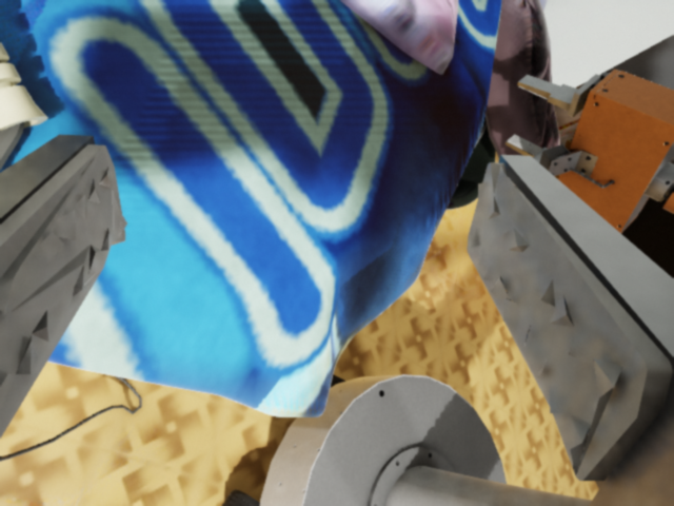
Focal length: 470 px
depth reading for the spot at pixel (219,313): 19.3 cm
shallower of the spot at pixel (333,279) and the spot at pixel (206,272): the spot at pixel (206,272)
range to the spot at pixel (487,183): 6.6 cm
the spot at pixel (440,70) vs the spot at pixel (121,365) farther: the spot at pixel (440,70)
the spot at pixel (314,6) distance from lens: 26.0 cm
